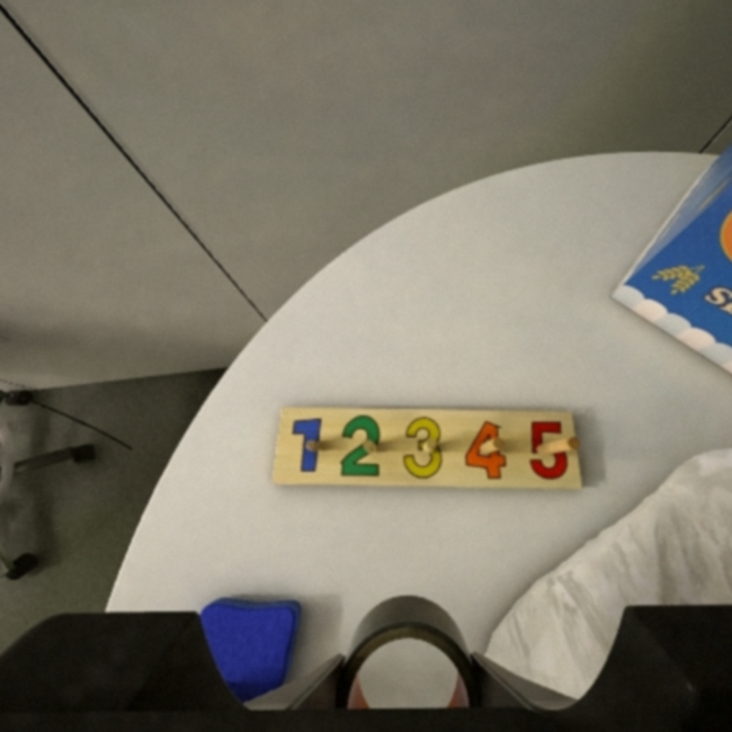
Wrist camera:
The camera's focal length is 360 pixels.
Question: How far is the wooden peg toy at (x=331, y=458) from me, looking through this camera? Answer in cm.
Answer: Roughly 25.8 cm.

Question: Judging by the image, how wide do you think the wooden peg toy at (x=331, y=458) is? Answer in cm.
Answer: I'd put it at 5.4 cm.

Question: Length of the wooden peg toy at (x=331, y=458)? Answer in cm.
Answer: Probably 20.1 cm.

